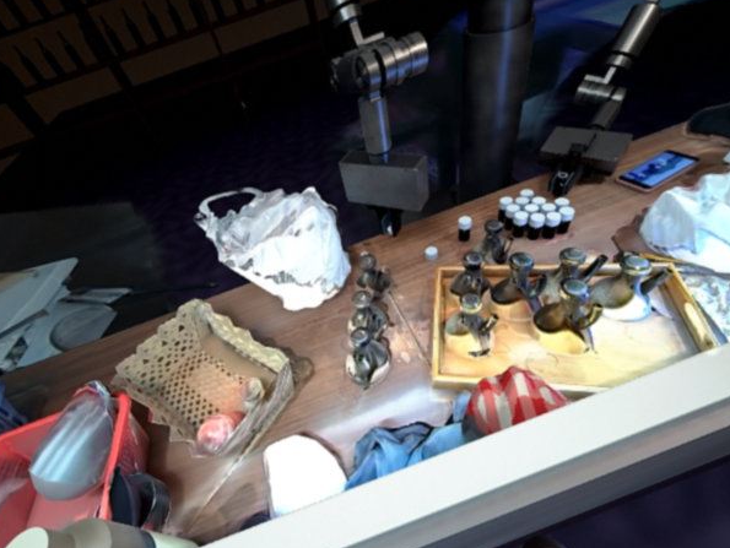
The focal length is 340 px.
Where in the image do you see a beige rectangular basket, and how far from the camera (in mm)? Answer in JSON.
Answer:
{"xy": [205, 348], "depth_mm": 686}

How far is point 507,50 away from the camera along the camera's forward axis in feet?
2.752

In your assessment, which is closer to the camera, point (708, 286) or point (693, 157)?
point (708, 286)

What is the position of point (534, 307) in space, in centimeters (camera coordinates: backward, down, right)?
(-60.2, 5.9, 28.4)

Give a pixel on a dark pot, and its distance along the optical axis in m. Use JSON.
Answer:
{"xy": [520, 292], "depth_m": 0.595}

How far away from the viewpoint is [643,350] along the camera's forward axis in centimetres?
53.6

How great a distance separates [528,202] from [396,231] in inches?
11.33

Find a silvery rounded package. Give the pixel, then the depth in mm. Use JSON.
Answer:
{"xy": [73, 451], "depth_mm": 447}

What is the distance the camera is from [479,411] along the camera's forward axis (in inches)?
14.39

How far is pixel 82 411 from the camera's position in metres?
0.481

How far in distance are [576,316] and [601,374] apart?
89mm

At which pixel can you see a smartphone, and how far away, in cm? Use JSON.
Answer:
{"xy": [658, 164], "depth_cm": 83.3}

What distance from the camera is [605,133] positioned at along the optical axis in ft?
2.695

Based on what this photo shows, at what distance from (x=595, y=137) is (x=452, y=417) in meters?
0.714

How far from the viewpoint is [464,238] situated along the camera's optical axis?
77.4cm

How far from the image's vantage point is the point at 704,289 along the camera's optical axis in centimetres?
58.8

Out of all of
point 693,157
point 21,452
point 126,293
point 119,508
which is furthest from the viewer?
point 126,293

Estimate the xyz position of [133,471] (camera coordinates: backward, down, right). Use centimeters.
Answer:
(-48.6, 30.9, -36.3)

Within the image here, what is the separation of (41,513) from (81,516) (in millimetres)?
84

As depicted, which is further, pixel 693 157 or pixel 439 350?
pixel 693 157

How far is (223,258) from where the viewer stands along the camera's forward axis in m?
0.644

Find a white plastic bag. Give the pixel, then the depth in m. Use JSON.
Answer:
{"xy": [308, 235], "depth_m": 0.632}
